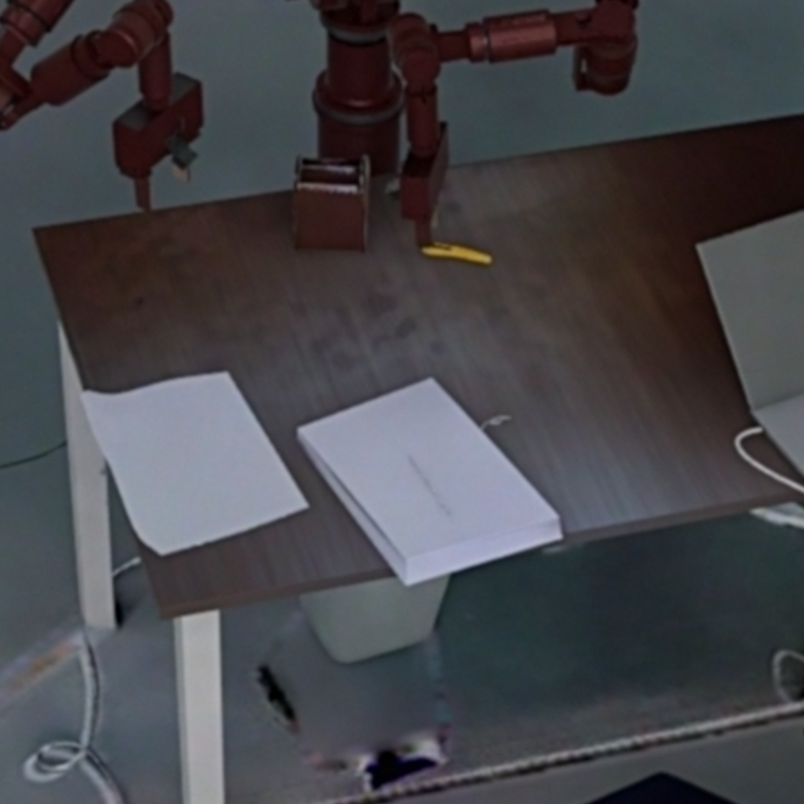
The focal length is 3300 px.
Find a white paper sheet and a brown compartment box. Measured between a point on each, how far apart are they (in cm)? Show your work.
White paper sheet: pixel (183, 480), depth ≈ 437.6 cm
Brown compartment box: pixel (326, 219), depth ≈ 471.4 cm
Gap in the image plane ≈ 41.3 cm
Depth gap = 471.4 - 437.6 = 33.8 cm
Distance = sqrt(gap in the image plane^2 + depth gap^2) = sqrt(41.3^2 + 33.8^2) = 53.4 cm
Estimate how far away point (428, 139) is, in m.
4.609
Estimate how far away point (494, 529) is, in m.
4.316
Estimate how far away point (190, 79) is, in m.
4.422
